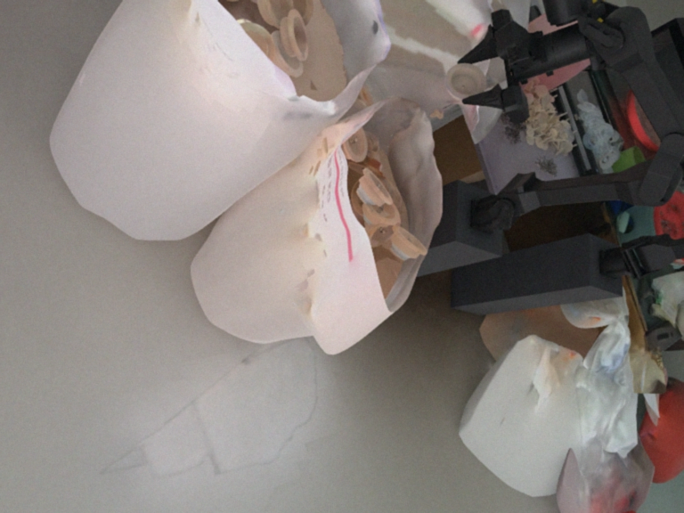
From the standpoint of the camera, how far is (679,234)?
163.8 cm

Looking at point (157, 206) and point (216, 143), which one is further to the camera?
point (157, 206)

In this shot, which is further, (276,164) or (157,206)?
(157,206)

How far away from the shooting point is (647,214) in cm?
157.9

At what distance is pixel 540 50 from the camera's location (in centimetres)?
83.8

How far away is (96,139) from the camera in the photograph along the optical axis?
3.415ft

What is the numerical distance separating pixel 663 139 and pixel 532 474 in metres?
1.261

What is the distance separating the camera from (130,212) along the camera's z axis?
3.776 ft

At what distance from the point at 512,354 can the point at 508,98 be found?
38.33 inches

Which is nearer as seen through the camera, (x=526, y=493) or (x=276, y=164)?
(x=276, y=164)

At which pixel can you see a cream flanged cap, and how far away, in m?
(456, 75), 0.952 m

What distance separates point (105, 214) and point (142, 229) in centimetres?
8.3

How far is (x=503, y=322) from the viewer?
180.7 cm

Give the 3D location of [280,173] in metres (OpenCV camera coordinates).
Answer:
(-0.122, -0.165, 1.067)

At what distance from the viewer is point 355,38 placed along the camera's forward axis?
101.9 centimetres

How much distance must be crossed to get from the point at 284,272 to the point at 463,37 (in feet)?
1.969

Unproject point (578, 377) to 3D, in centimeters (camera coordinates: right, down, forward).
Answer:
(73.7, 37.6, 168.2)

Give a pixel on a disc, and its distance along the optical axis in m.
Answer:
[381, 196], 0.940 m

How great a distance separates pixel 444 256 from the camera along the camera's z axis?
1.238 meters
